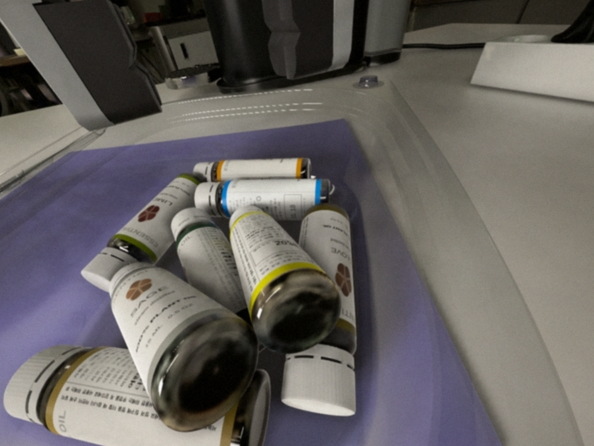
### From this vantage point, how far off is the black power cable seen at (415,45)?
458 mm or so.

### Depth order question: does the white bottle seen at (309,315) come after the spot at pixel (263,197) going away from the camera?
no

### Estimate how far from the lens the white power strip seen at (517,59) is.
Roughly 253 mm.

### Estimate how far the spot at pixel (302,187) lies from the white bottle seen at (309,315) in the physical scene.
They're about 77 mm apart.

